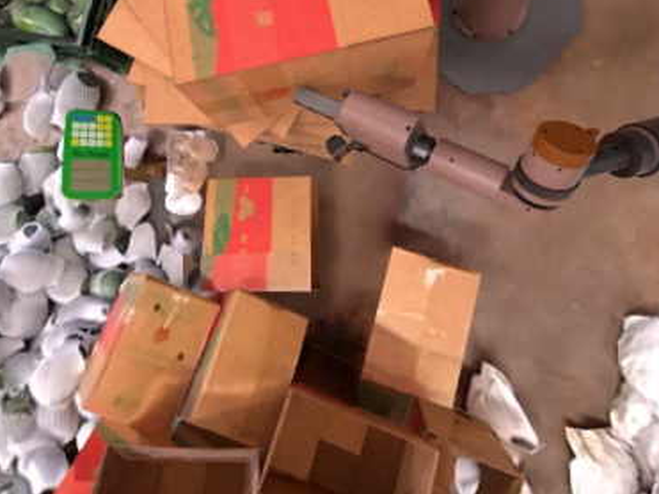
[request] Which one is less deep in the scene, point (11, 41) or point (325, 22)?
[reply] point (325, 22)
[request] What's the z-distance of point (11, 194) from the camera? Report lengths in feet. Leave out the unit.
[reply] 5
[request] Of the two, point (489, 70) and point (203, 327), which one is farther back?
[reply] point (489, 70)
